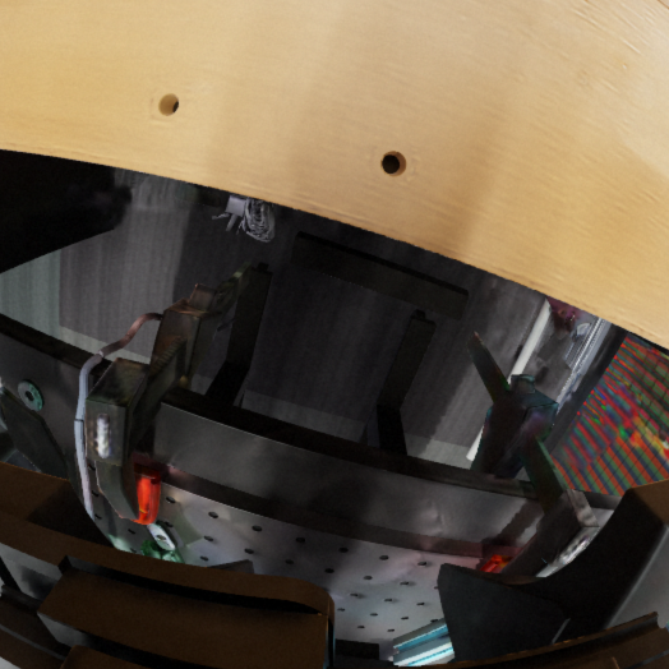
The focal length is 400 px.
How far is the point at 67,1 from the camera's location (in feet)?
0.30

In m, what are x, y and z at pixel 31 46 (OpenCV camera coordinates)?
(-0.126, -0.119, 0.099)

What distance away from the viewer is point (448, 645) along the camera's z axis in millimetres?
222

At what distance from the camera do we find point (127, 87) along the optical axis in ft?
0.36

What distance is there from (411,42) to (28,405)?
0.27 metres

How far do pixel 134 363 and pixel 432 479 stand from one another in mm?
159

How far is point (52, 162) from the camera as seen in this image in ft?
2.17

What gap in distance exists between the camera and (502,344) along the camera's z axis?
107.9cm

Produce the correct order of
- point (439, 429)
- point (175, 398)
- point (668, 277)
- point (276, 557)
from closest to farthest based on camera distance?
point (668, 277) → point (175, 398) → point (276, 557) → point (439, 429)

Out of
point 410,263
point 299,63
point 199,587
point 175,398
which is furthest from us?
point 410,263

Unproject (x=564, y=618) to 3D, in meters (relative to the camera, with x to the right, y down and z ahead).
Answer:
(0.042, 0.051, 0.050)

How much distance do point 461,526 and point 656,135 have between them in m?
0.23

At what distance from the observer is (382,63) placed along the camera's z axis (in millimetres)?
107

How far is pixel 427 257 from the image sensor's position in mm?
990

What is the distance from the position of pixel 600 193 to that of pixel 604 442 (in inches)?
39.59

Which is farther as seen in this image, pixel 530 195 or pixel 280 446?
pixel 280 446

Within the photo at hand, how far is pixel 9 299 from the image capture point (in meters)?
1.08

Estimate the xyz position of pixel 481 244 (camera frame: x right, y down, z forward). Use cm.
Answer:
(5.2, -3.1, 13.0)

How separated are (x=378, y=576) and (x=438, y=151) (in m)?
0.23

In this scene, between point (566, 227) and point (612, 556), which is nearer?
point (612, 556)

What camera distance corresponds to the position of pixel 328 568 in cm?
21.9

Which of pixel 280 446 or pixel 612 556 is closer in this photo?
pixel 612 556
